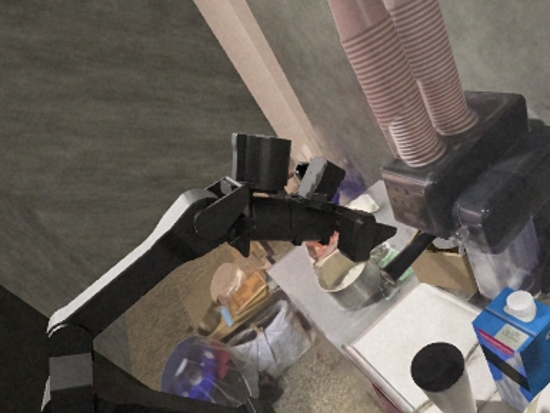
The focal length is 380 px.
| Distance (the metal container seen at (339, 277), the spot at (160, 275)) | 836 mm |
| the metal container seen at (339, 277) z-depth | 1219 mm |
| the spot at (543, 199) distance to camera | 528 mm |
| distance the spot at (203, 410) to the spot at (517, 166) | 578 mm |
